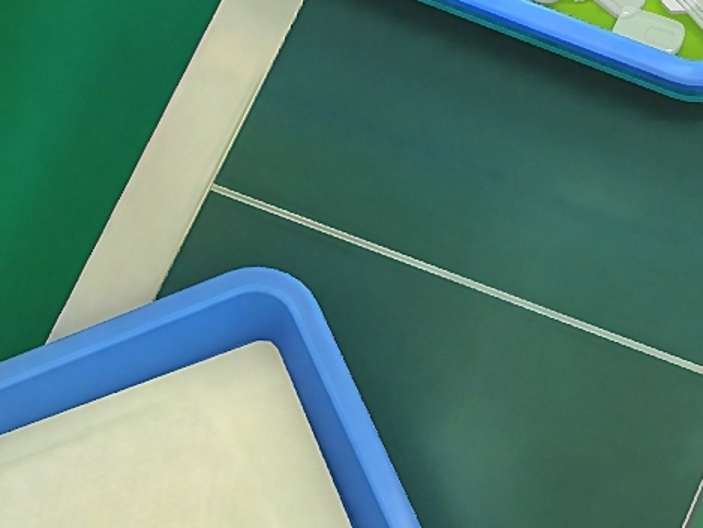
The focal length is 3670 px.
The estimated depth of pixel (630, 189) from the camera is 1.91 m.
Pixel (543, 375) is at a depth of 1.87 m.
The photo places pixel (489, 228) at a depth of 1.90 m.
